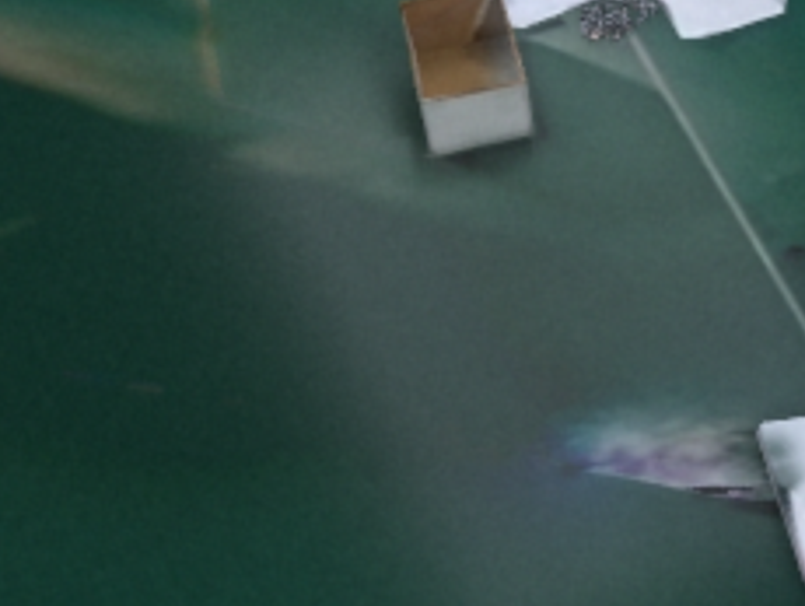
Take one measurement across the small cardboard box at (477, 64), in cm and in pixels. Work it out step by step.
Physical size ≈ 9.1 cm
Opposite edges: (413, 79), (518, 56)
Size in pixels = sqrt((518 - 413)^2 + (79 - 56)^2) = 107 px
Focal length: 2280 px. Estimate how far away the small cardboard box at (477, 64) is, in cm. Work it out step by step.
Depth = focal length * physical size / size in pixels = 2280 * 9.1 / 107 = 193.9 cm
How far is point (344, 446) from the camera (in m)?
1.724
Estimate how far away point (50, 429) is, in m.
1.732
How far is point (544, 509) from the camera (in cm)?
169.4
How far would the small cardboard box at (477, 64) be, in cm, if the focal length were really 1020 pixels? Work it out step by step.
Depth = focal length * physical size / size in pixels = 1020 * 9.1 / 107 = 86.7 cm
